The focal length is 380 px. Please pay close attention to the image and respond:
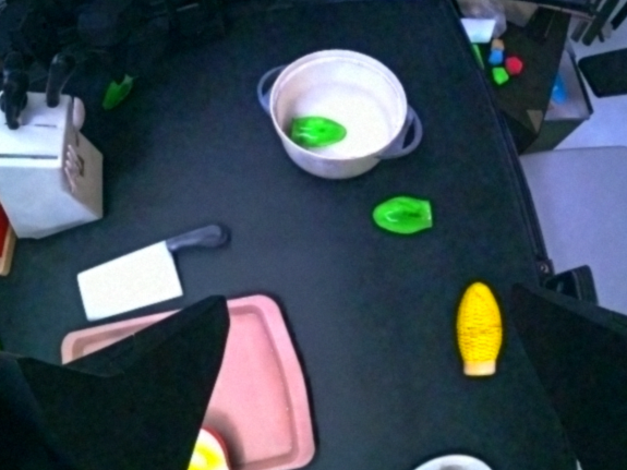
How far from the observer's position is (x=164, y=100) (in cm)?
37.6

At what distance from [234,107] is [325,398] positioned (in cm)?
29.1

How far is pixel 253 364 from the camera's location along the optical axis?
30.2 centimetres

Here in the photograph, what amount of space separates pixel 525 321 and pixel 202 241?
10.78 inches

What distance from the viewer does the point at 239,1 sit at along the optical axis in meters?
0.418

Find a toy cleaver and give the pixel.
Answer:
(144, 267)

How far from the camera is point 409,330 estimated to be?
1.017ft

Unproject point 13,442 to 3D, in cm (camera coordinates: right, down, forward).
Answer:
(-4.7, 3.2, 4.0)

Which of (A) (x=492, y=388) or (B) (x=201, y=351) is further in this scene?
(A) (x=492, y=388)

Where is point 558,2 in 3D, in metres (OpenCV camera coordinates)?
(0.375, -0.368, 0.427)

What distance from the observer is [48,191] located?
0.260 meters

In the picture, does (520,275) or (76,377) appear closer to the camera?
(76,377)

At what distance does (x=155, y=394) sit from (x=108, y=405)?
1.5 cm

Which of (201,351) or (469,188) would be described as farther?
(469,188)

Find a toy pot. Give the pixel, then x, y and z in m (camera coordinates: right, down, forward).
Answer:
[378, 93], at (0.061, -0.135, 0.341)

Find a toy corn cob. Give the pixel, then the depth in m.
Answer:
(479,353), 0.272 m

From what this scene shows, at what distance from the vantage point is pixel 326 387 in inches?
11.75

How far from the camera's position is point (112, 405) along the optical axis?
0.183 ft

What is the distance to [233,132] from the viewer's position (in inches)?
14.30

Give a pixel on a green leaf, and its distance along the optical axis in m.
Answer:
[407,211], 0.327 m

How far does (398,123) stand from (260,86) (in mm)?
126
